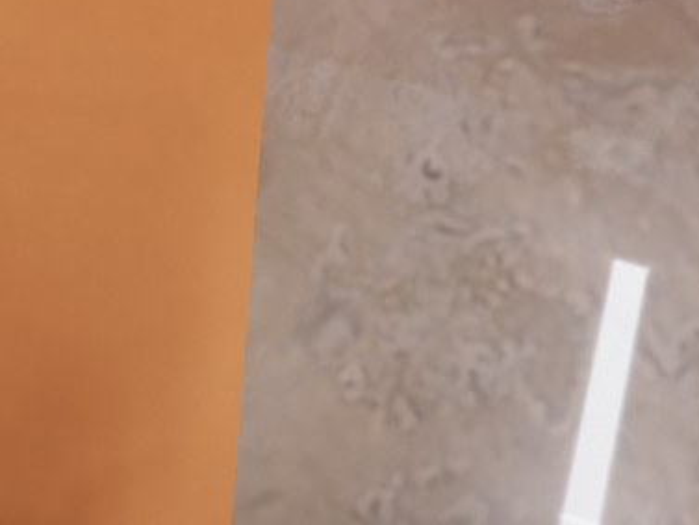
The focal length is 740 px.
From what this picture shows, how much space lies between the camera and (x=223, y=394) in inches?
4.02

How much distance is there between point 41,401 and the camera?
3.86 inches

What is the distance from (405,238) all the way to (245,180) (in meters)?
0.03

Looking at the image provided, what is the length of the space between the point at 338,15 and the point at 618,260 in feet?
0.19

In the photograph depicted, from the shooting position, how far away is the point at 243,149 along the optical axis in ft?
0.38

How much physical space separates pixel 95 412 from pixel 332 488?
0.03 m

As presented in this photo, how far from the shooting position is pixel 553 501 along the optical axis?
0.10 metres

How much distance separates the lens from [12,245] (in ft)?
0.34

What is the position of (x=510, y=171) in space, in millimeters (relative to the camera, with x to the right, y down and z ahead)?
(25, -14, 120)

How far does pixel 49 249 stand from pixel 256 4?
2.06 inches

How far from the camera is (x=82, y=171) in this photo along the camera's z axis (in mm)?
109

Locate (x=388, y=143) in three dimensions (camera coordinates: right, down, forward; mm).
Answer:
(6, -18, 119)

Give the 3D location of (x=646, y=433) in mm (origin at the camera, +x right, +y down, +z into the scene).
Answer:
(42, 24, 110)

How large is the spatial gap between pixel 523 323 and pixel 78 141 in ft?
0.24

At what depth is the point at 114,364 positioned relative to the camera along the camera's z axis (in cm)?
10.1

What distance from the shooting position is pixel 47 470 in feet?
0.31

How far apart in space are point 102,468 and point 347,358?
0.122 feet

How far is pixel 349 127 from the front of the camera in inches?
4.69
